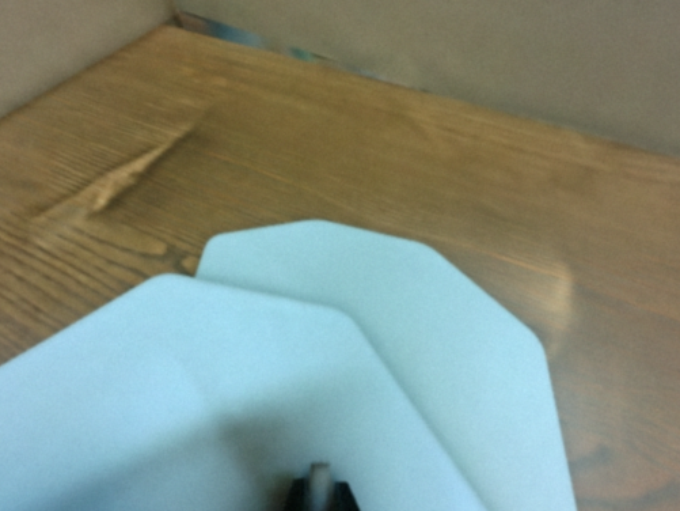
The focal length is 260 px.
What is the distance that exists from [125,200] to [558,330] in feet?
0.995

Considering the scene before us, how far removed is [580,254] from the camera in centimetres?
20.1

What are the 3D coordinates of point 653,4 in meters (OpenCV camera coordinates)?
(0.194, -0.156, 0.210)

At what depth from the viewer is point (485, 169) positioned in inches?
9.33

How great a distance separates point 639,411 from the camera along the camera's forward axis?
0.498 ft

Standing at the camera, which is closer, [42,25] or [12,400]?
[12,400]

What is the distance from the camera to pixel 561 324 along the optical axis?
0.173 metres

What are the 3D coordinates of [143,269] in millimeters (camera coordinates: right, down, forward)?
(-132, 11, 158)

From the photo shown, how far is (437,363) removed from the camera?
147 mm

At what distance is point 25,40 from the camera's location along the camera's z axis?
8.53 inches

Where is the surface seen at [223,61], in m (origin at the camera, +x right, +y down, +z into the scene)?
(-0.131, -0.205, 0.289)

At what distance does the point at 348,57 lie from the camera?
0.285 metres

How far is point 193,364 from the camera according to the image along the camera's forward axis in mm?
112

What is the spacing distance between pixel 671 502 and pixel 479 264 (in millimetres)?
134

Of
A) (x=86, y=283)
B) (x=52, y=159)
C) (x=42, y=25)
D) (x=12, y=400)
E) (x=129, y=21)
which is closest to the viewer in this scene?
(x=12, y=400)

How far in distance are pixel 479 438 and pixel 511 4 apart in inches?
11.49

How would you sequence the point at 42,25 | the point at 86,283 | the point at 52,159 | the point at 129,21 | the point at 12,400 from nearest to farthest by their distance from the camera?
1. the point at 12,400
2. the point at 86,283
3. the point at 52,159
4. the point at 42,25
5. the point at 129,21

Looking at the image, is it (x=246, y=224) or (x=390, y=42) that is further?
(x=390, y=42)

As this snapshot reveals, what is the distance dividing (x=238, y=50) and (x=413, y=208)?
273mm

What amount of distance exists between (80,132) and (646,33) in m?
0.435

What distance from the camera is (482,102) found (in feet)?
0.914

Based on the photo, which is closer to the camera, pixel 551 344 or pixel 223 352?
pixel 223 352

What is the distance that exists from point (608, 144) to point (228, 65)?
0.364 meters
